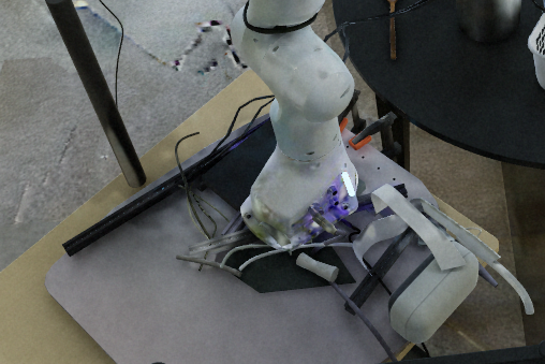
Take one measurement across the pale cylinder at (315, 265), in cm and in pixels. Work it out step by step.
True size ~ 7.5 cm
Opposite edges: (298, 256), (336, 276)
Apparent size = sqrt((336 - 298)**2 + (276 - 256)**2) = 43 px
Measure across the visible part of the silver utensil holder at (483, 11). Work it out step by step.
True size ~ 13.0 cm
Opposite edges: (456, 6), (521, 3)
Apparent size = sqrt((521 - 456)**2 + (6 - 3)**2) = 65 px
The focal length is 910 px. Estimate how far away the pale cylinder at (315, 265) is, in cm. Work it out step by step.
Depth = focal length * true size / apparent size = 910 * 7.5 / 43 = 158.7 cm
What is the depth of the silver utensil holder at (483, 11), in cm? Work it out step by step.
Depth = focal length * true size / apparent size = 910 * 13.0 / 65 = 182.0 cm
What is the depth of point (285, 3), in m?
1.270
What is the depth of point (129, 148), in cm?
168.5
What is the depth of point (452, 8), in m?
1.943
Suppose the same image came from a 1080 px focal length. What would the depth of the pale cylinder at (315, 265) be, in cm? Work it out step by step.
Depth = focal length * true size / apparent size = 1080 * 7.5 / 43 = 188.4 cm
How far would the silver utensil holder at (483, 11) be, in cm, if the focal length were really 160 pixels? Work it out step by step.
Depth = focal length * true size / apparent size = 160 * 13.0 / 65 = 32.0 cm
